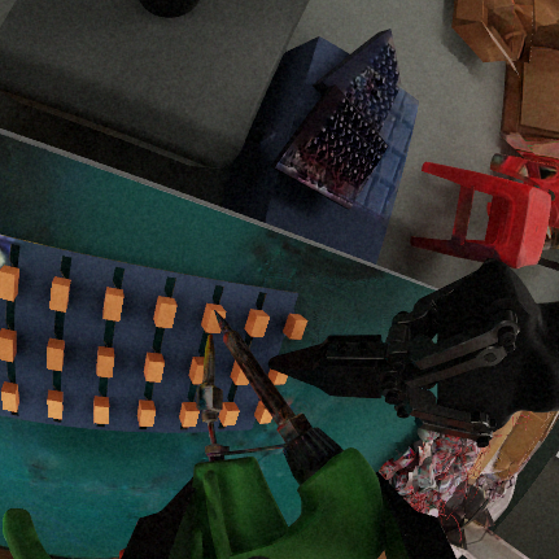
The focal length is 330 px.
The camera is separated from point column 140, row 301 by 14.2 cm.
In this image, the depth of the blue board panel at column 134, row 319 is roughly 14.3 cm.
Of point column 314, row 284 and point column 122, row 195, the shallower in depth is point column 122, row 195.
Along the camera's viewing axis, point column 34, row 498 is 14.5 cm out.
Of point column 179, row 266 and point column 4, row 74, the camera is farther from point column 4, row 74.
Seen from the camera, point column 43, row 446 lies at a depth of 14.0 cm.
